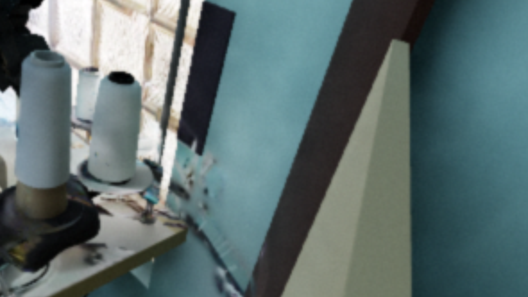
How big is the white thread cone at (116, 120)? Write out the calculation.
Physical size ≈ 17.7 cm
Edges: (109, 185), (122, 71)
Size in pixels = √((122 − 109)² + (185 − 71)²) = 115 px
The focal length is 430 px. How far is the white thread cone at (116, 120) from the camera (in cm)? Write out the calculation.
Depth = focal length × physical size / size in pixels = 430 × 17.7 / 115 = 66.2 cm
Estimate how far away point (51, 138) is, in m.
0.52
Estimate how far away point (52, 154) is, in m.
0.53
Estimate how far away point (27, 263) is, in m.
0.56
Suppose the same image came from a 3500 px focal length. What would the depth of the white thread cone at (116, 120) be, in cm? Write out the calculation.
Depth = focal length × physical size / size in pixels = 3500 × 17.7 / 115 = 538.7 cm
